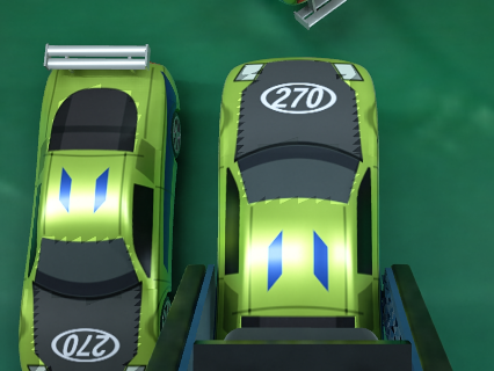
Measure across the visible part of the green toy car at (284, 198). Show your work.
Real span: about 5.2 cm
Endpoints: (218, 198), (378, 198)
Span in the image = 378 - 218 = 160 px
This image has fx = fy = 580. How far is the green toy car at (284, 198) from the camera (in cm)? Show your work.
Depth = focal length * real span / span in the image = 580 * 5.2 / 160 = 18.9 cm
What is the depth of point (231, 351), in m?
0.071
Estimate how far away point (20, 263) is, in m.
0.249
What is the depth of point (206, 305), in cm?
17.0
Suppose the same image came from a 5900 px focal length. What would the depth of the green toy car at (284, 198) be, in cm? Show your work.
Depth = focal length * real span / span in the image = 5900 * 5.2 / 160 = 191.8 cm
